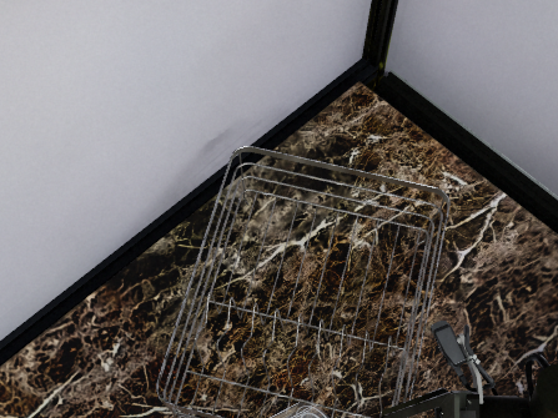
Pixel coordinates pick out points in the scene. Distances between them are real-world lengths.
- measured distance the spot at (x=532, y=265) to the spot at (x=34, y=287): 0.7 meters.
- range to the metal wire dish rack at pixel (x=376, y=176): 1.5 meters.
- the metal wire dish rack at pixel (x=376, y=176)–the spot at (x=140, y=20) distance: 0.4 meters.
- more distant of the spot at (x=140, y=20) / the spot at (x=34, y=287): The spot at (x=34, y=287).
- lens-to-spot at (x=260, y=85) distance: 1.6 meters.
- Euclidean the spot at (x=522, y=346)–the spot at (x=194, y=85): 0.6 meters.
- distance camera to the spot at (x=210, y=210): 1.6 meters.
